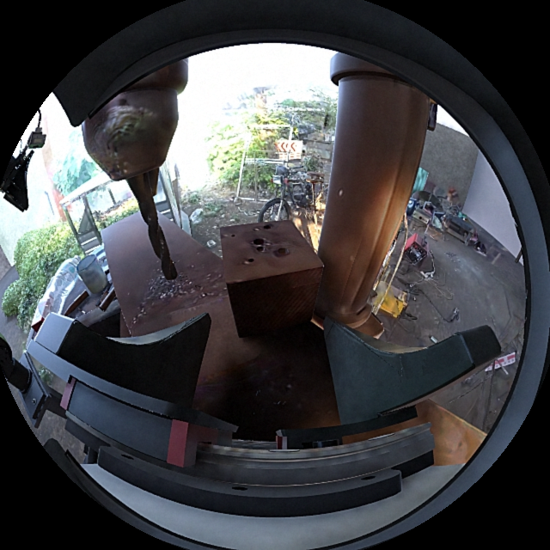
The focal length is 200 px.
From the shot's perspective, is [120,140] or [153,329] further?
[153,329]

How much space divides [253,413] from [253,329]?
6.4cm

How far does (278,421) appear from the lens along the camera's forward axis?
105 millimetres

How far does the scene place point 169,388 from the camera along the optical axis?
78mm

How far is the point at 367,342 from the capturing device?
83 millimetres

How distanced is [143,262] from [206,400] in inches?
7.67

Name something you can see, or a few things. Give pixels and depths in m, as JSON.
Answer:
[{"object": "brown block", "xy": [264, 269], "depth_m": 0.125}]

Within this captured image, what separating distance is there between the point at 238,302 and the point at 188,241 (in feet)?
0.568

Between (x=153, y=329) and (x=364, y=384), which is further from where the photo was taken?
(x=153, y=329)

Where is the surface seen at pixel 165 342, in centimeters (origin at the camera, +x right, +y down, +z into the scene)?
(-5.1, 3.1, 7.9)

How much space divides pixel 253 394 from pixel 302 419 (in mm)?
37

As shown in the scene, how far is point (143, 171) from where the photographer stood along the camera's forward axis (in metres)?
0.057

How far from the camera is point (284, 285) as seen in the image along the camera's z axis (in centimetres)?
12.9

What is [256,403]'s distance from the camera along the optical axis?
0.114 m

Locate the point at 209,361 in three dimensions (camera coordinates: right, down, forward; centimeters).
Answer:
(-5.0, 6.6, 13.6)

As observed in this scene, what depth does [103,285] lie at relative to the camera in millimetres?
388

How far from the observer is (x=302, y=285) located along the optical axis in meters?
0.135

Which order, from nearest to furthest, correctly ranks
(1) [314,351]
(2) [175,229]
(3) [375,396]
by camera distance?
(3) [375,396], (1) [314,351], (2) [175,229]
